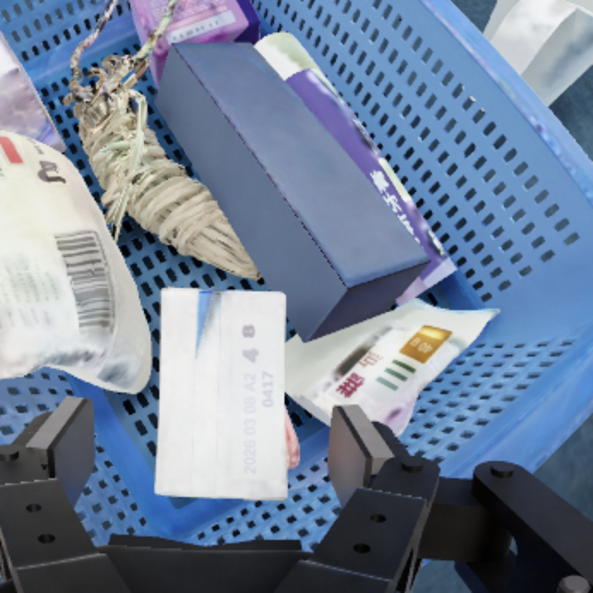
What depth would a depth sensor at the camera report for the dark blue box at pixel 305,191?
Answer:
9in.
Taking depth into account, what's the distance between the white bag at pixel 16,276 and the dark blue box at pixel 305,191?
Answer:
5in.
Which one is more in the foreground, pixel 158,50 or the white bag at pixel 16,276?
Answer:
The white bag at pixel 16,276.
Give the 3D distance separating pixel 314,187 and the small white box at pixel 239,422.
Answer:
4in.
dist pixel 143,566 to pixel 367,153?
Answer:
9in.
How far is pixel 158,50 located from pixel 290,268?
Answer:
6in.
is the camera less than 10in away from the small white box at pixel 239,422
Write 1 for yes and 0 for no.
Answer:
1
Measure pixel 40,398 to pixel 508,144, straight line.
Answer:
9in.
